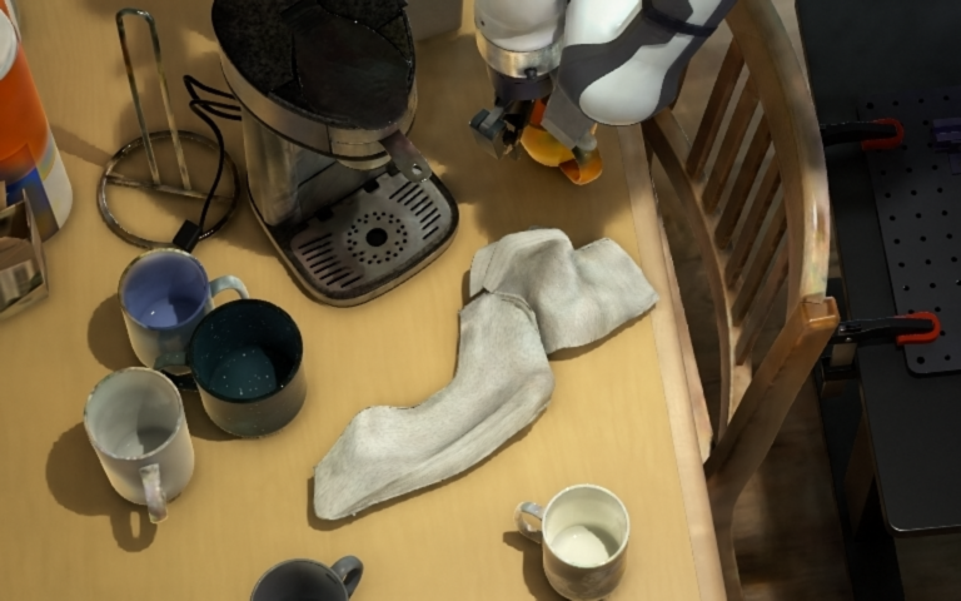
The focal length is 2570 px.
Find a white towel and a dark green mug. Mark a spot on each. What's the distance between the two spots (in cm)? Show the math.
White towel: at (523, 289), depth ≈ 244.5 cm
Dark green mug: at (247, 400), depth ≈ 232.2 cm
Difference across the image ≈ 27.1 cm
Depth difference = 244.5 − 232.2 = 12.3 cm
Distance = √(difference across the image² + depth difference²) = √(27.1² + 12.3²) = 29.8 cm
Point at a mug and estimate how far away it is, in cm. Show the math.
Position in the image: (173, 311)
Edge pixels: (136, 257), (196, 327)
Apparent size = √((196 − 136)² + (327 − 257)²) = 92 px
Real size ≈ 8.8 cm
Depth = focal length × real size / apparent size = 2570 × 8.8 / 92 = 245.8 cm
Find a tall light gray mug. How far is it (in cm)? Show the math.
Position in the image: (124, 416)
Edge pixels: (102, 464), (186, 422)
Apparent size = √((186 − 102)² + (464 − 422)²) = 94 px
Real size ≈ 8.4 cm
Depth = focal length × real size / apparent size = 2570 × 8.4 / 94 = 229.7 cm
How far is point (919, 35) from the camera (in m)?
2.580
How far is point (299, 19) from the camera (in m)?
2.233
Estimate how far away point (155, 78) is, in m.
2.585
